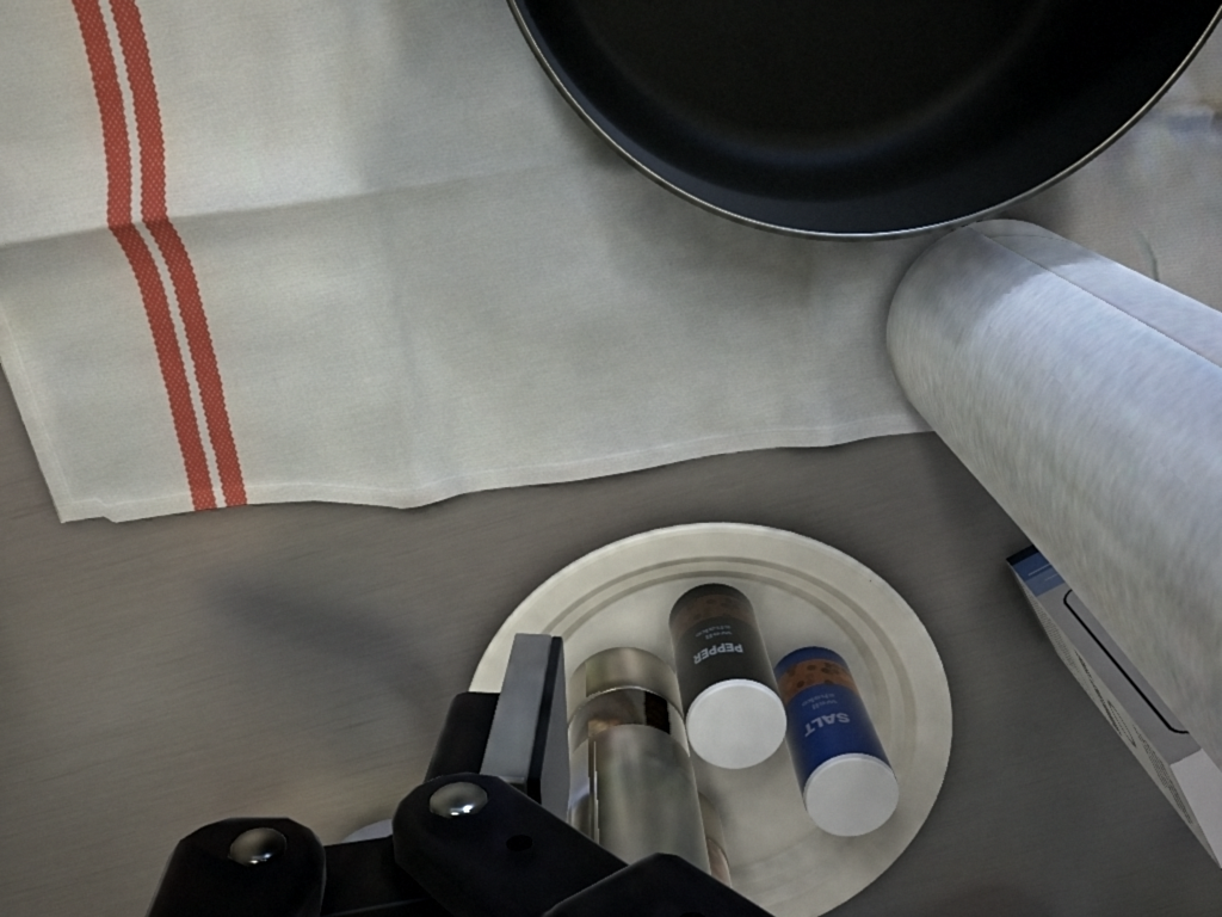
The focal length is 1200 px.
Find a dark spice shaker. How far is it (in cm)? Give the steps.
Position in the image: (723, 631)
Edges: (679, 688), (770, 662)
Apparent size = √((770 − 679)² + (688 − 662)²) = 95 px
True size ≈ 3.9 cm
Distance from the camera = focal length × true size / apparent size = 1200 × 3.9 / 95 = 49.3 cm
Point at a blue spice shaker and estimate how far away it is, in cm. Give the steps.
Position in the image: (853, 764)
Edges: (790, 759), (872, 723)
Apparent size = √((872 − 790)² + (759 − 723)²) = 90 px
True size ≈ 3.8 cm
Distance from the camera = focal length × true size / apparent size = 1200 × 3.8 / 90 = 50.7 cm
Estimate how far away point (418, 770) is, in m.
0.578
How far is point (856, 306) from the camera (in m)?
0.502
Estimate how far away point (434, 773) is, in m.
0.125
